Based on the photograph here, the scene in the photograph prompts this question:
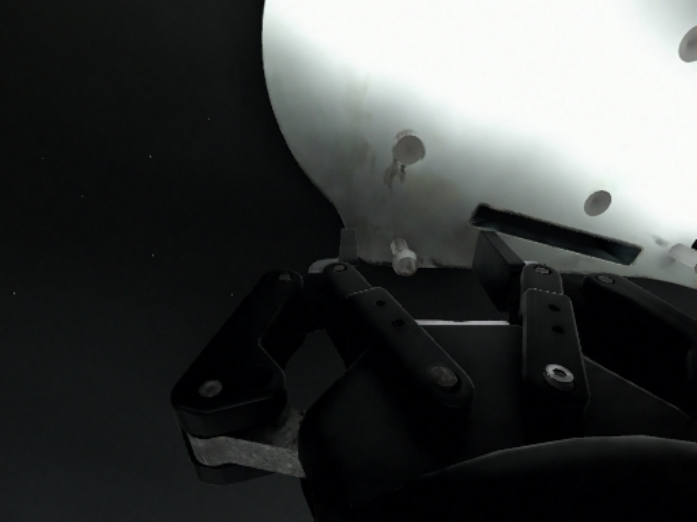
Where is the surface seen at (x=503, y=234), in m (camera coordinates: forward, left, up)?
(0.174, -0.079, 0.014)

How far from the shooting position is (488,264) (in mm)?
149

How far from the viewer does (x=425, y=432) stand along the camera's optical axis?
66 mm

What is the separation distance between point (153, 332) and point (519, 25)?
9.98 inches

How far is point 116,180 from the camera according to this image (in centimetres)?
17.6

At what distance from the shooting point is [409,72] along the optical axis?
0.458 feet

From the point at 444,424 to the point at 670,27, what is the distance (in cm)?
18.0

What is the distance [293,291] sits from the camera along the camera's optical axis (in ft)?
0.355

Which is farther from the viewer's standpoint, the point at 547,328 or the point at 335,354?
the point at 335,354

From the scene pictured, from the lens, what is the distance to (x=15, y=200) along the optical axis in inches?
7.04

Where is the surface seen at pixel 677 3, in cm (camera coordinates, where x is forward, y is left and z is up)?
(13.2, -12.7, 10.0)

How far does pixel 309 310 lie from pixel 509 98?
12.3 cm

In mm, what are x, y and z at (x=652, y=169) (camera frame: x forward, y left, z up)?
(161, -144, 44)

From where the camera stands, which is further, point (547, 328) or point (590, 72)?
point (590, 72)

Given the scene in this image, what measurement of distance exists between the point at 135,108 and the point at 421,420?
18.1cm

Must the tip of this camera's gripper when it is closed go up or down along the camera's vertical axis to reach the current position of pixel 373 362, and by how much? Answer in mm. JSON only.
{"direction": "down", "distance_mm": 33}

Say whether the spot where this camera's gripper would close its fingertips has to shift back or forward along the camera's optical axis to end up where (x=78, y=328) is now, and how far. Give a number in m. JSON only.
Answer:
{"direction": "forward", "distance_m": 0.049}

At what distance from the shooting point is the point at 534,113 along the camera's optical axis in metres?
0.148

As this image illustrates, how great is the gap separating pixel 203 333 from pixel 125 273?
0.191ft

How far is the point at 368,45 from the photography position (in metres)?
0.135

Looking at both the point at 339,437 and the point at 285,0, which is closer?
the point at 339,437

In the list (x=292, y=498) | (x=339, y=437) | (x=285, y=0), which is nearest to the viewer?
(x=339, y=437)

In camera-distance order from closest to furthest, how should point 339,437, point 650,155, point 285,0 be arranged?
point 339,437, point 285,0, point 650,155

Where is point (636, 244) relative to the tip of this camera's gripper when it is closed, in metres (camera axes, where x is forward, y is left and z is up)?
(0.011, -0.119, 0.000)

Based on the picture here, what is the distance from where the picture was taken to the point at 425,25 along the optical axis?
132 millimetres

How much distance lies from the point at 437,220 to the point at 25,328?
0.261m

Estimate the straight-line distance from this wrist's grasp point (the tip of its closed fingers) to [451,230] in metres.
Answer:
0.021
